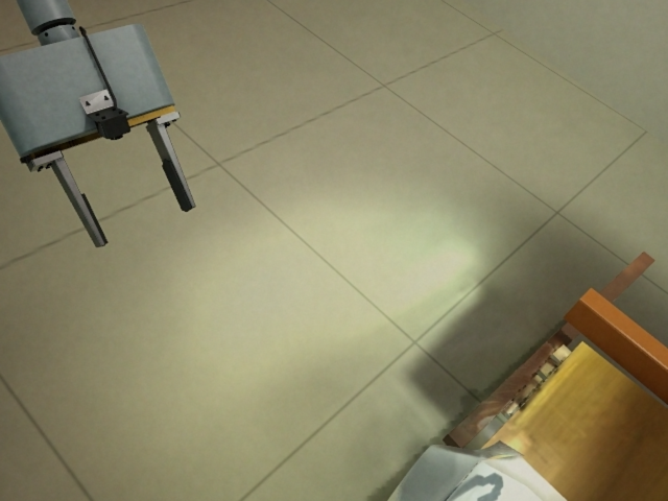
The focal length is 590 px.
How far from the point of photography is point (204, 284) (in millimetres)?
1614

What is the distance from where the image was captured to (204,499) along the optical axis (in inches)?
49.85

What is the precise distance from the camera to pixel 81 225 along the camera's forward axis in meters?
1.653

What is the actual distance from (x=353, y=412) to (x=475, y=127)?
1.361 meters

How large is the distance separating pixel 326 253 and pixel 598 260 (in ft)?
3.130

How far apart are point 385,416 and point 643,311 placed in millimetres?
990

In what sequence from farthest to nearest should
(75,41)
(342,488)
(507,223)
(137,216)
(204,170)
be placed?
(507,223)
(204,170)
(137,216)
(342,488)
(75,41)

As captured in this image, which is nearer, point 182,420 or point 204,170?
point 182,420

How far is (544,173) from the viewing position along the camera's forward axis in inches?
88.87

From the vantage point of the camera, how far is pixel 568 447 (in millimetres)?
1007

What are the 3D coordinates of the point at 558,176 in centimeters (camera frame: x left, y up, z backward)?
(-86.3, 28.2, -226.4)

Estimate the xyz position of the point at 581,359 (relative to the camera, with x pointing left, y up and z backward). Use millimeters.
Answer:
(-476, -209, -1133)

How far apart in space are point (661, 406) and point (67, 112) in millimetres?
1105

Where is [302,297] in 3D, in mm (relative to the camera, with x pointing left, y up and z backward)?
(89, -133, -1654)

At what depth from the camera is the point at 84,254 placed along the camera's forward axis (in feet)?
5.234

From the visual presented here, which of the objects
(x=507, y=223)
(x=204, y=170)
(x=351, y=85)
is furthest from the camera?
(x=351, y=85)

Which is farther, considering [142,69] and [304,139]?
[304,139]

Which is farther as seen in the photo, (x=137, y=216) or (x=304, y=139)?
(x=304, y=139)

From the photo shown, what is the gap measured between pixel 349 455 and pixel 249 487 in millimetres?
243

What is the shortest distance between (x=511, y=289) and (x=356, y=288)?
19.91 inches

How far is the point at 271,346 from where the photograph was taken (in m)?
1.537

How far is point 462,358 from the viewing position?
1.638 meters

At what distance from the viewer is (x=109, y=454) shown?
1284 mm
